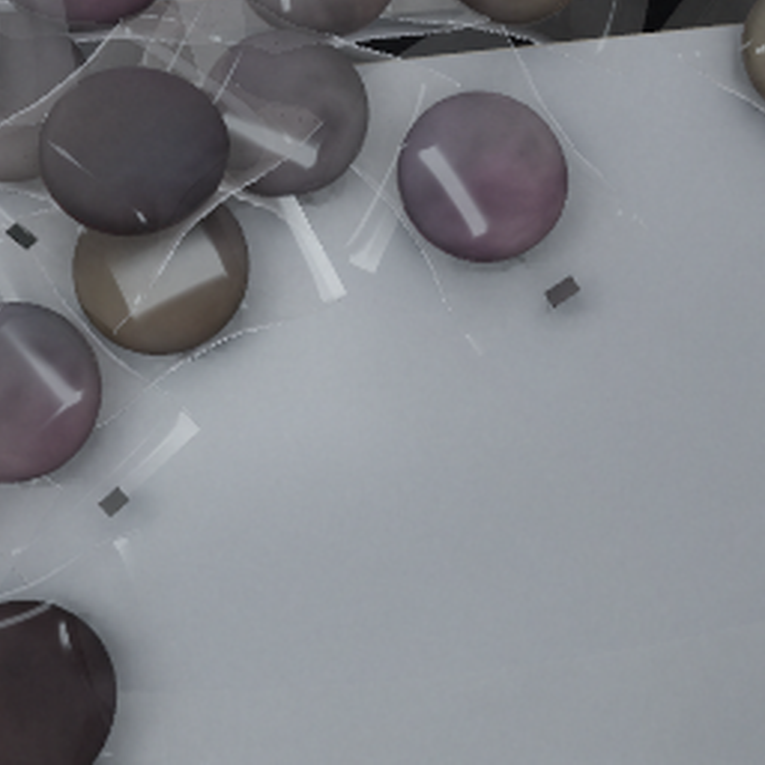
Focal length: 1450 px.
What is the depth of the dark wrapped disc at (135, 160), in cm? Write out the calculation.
Actual size ~ 4.8 cm
Endpoints: (61, 86), (197, 222)
Size in pixels = sqrt((197 - 61)**2 + (222 - 86)**2) = 192 px
Depth = focal length * actual size / size in pixels = 1450 * 4.8 / 192 = 36.2 cm
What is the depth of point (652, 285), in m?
0.398
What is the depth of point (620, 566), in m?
0.384
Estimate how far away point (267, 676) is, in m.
0.371
